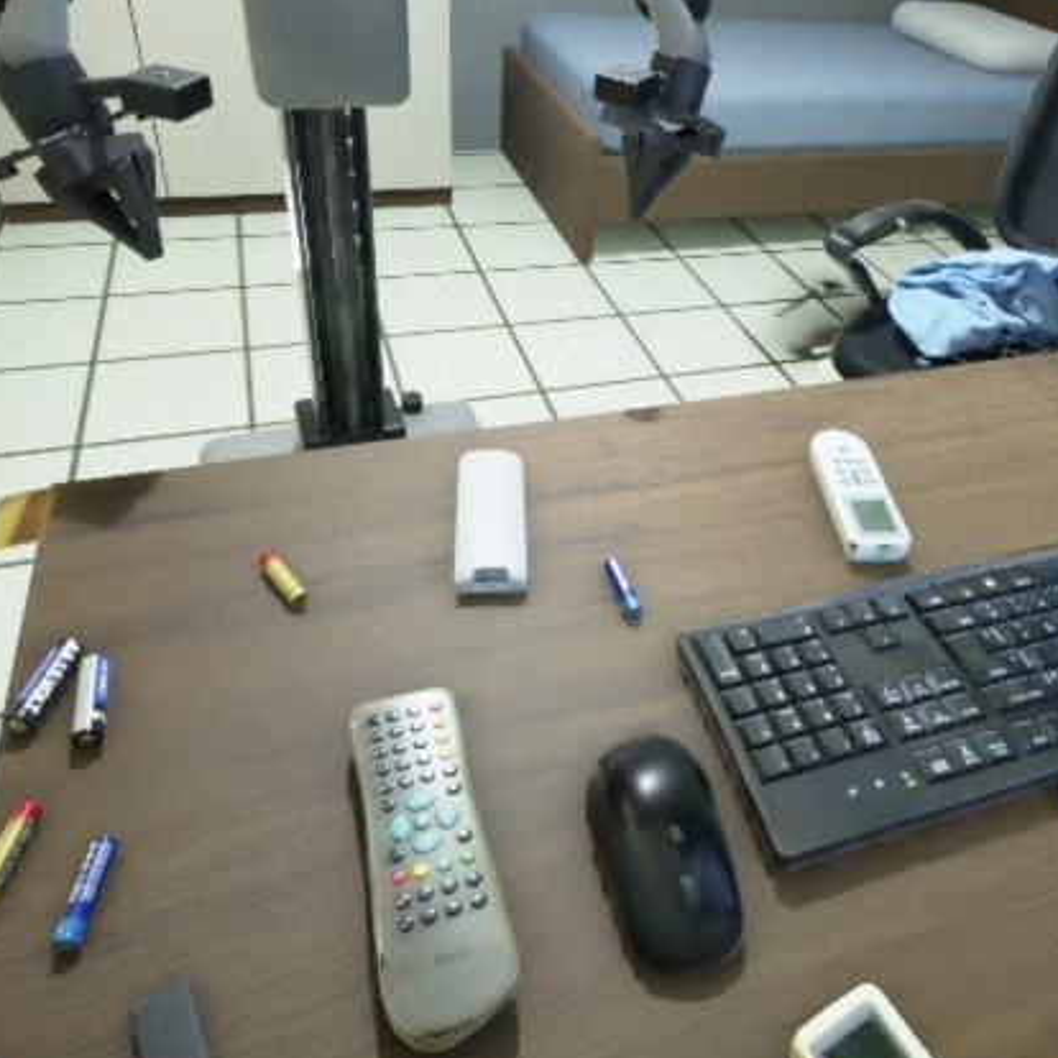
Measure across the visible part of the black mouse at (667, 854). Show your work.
Actual span ~ 5.8 cm
Endpoints: (605, 875), (725, 835)
Span in pixels = sqrt((725 - 605)**2 + (875 - 835)**2) = 126 px
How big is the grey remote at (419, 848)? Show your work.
Actual span ~ 15.7 cm
Endpoints: (382, 700), (466, 1037)
Span in pixels = sqrt((466 - 382)**2 + (1037 - 700)**2) = 347 px
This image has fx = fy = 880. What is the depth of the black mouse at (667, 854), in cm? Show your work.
Distance from the camera = focal length * actual span / span in pixels = 880 * 5.8 / 126 = 40.5 cm
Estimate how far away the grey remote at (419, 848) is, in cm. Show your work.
Distance from the camera = focal length * actual span / span in pixels = 880 * 15.7 / 347 = 39.8 cm
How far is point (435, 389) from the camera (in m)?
1.992
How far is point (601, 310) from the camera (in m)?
2.377
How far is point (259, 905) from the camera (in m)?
0.388
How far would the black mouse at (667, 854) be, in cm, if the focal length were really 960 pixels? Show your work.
Distance from the camera = focal length * actual span / span in pixels = 960 * 5.8 / 126 = 44.2 cm
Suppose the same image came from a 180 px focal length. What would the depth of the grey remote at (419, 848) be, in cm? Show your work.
Distance from the camera = focal length * actual span / span in pixels = 180 * 15.7 / 347 = 8.1 cm
